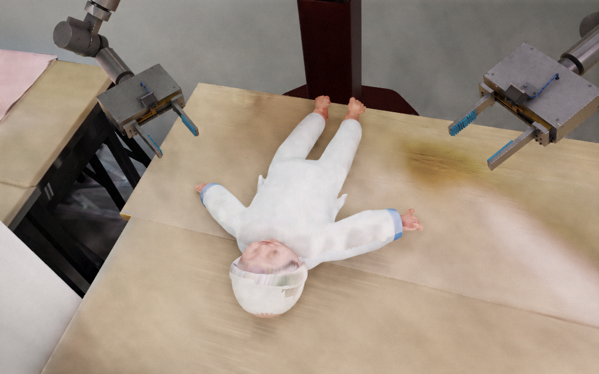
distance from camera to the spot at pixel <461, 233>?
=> 90.8 cm, roughly.
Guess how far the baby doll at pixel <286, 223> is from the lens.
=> Around 83.2 cm.
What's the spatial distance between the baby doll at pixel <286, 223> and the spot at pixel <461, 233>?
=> approx 32.5 cm
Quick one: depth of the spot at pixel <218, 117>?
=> It's 115.6 cm away.
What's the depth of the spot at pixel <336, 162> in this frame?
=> It's about 91.7 cm away.
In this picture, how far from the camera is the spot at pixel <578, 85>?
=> It's about 71.2 cm away.
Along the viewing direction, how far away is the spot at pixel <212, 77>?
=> The depth is 241.5 cm.
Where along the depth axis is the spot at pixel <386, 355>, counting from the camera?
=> Roughly 78.8 cm from the viewpoint.
